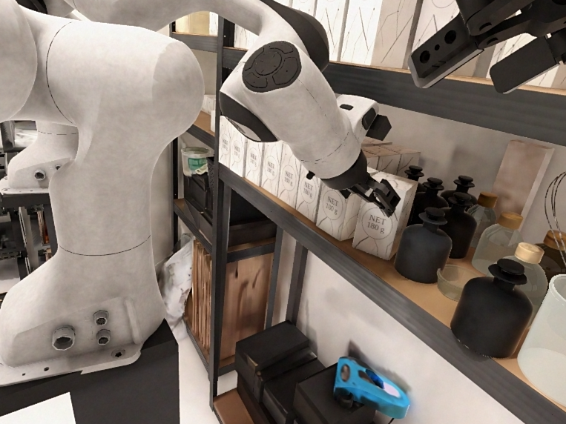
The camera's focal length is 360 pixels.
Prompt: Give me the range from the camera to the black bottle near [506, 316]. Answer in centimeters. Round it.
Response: 46

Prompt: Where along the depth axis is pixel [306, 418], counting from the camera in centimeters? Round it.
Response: 126

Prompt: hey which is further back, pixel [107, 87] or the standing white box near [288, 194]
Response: standing white box near [288, 194]

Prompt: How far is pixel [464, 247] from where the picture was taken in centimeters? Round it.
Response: 72

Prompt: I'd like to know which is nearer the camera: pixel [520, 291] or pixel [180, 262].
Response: pixel [520, 291]

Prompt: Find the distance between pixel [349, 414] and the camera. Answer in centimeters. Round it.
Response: 118

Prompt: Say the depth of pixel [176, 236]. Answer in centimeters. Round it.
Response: 202

